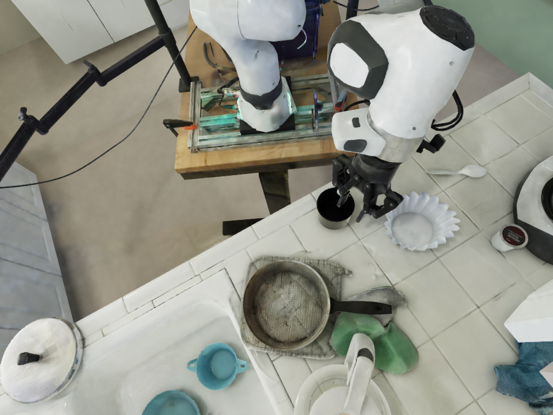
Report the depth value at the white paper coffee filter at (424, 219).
Looks like 0.677 metres.
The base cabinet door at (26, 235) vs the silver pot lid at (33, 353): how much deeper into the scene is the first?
The gap is 0.872 metres.
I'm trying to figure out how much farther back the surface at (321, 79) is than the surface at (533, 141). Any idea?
It's 0.326 metres deeper.
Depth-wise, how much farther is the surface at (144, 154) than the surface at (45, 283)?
It's 0.525 metres deeper.
